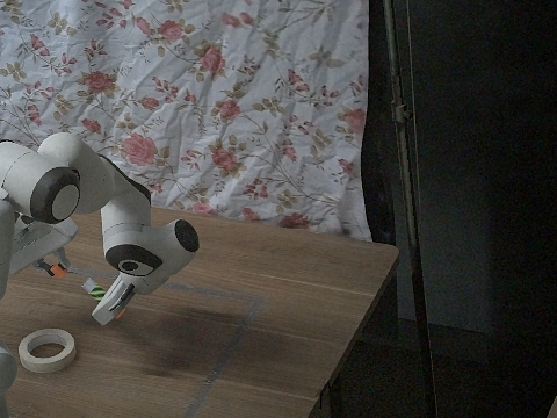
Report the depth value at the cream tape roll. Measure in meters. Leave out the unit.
4.56
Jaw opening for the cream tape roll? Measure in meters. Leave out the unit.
0.12
